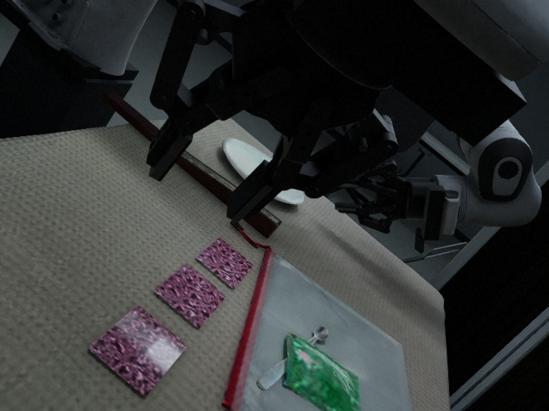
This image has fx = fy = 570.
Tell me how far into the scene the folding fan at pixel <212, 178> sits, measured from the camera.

83.1 cm

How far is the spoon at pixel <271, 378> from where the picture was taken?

55.2 cm

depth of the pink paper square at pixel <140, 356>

46.6 cm

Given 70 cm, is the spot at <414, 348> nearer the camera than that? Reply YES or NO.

NO

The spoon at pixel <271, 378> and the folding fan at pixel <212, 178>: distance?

35.8 cm

